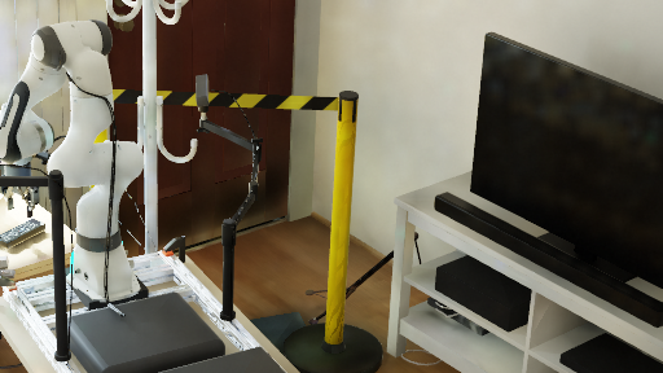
Q: Quick one: the white coat rack located at column 145, row 118 or pixel column 381, row 152, which is farther out from the camera?
A: pixel column 381, row 152
Q: Need depth of pixel column 583, row 174 from the camera. I need it in meters. Digits only.
A: 4.54
Q: Guess how far pixel column 198, row 271 is from the lens. I need it in meters. Digits only.
A: 4.21
Q: Q: distance between the white coat rack located at column 145, row 118 and pixel column 548, row 358 (meters)? Digits only.
A: 1.48
Q: What is the depth value of pixel column 623, row 130 (meters)? Digits only.
A: 4.37
Q: Checking: how far is pixel column 198, row 271 from pixel column 623, row 130 (meters)? Digits only.
A: 1.32
Q: Has pixel column 494, row 53 got more than 3 m of space between it and the camera? (Y/N)
A: Y
